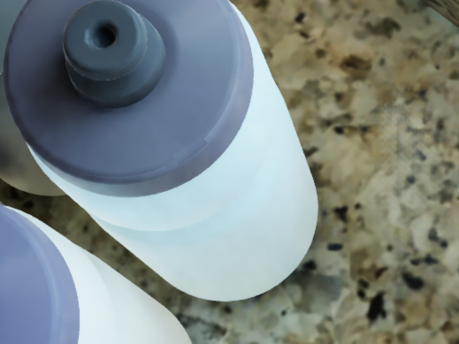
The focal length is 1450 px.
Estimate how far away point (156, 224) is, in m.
0.411
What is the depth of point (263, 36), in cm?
59.7
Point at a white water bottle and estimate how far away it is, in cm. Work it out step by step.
Location: (204, 152)
Edges: (85, 209), (256, 39)
Size in the image = √((256 − 85)² + (209 − 39)²) = 241 px
Actual size ≈ 6.6 cm
Depth = focal length × actual size ÷ size in the image = 1450 × 6.6 ÷ 241 = 39.7 cm
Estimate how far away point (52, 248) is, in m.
0.379
